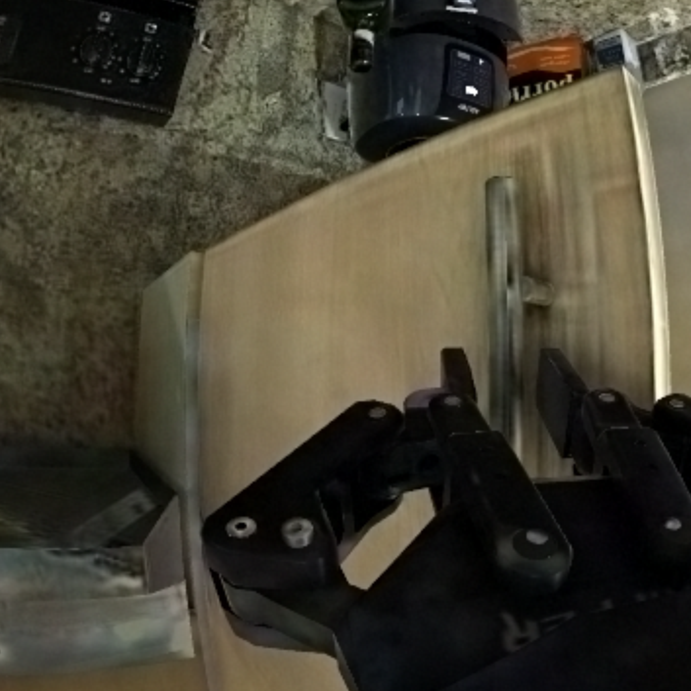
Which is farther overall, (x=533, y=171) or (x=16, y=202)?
(x=16, y=202)

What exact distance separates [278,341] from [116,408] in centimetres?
45.8

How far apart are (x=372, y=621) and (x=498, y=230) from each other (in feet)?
0.44

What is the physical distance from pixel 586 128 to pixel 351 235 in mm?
149

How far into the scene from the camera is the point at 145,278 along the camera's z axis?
2.381 feet

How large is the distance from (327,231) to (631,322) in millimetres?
196

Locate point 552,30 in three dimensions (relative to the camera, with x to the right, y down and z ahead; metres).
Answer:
(0.403, -0.643, 0.857)

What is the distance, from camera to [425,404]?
0.14 meters

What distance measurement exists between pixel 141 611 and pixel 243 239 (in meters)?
0.35

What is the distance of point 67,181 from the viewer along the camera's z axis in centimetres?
66.0

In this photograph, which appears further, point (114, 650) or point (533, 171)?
point (114, 650)

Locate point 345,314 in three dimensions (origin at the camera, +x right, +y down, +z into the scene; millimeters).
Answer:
(0, -17, 288)

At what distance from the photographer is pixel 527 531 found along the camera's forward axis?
0.237ft

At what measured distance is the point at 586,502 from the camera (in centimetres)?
8.7

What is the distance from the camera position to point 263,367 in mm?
365

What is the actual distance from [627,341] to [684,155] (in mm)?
910

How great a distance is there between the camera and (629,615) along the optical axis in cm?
3.8

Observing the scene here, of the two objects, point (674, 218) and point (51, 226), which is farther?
point (674, 218)

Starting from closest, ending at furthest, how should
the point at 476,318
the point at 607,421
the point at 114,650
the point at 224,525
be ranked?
the point at 224,525
the point at 607,421
the point at 476,318
the point at 114,650

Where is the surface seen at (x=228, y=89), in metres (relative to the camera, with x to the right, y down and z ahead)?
(-0.213, -0.428, 0.797)

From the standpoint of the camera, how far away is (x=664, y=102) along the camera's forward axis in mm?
819

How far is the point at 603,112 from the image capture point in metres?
0.17

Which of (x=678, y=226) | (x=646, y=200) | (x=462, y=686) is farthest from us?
(x=678, y=226)
